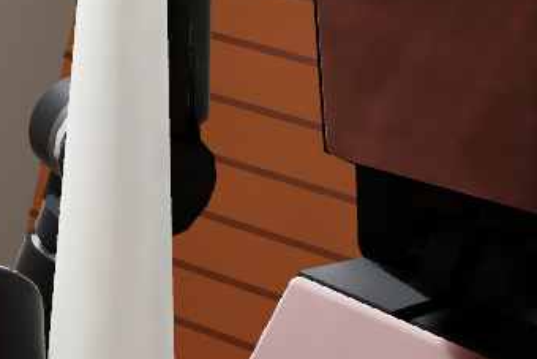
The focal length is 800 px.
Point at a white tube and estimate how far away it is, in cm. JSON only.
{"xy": [112, 328], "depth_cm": 8.1}
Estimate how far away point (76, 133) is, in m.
0.099
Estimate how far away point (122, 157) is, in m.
0.094
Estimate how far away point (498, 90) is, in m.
0.060
